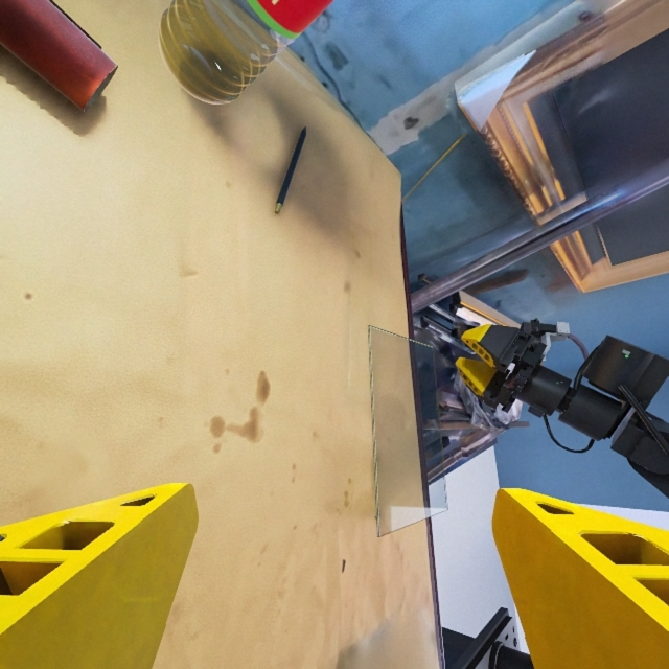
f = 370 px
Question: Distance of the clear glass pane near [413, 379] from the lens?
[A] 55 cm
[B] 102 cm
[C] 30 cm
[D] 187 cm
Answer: A

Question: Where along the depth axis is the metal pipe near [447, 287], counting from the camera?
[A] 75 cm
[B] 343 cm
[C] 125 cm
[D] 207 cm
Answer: A

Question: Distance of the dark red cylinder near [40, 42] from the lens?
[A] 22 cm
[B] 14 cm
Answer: A

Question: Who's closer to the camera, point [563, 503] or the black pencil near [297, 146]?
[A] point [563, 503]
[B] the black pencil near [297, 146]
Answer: A

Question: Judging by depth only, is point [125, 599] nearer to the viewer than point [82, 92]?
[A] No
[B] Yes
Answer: B

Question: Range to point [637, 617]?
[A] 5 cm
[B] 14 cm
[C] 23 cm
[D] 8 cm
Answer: A

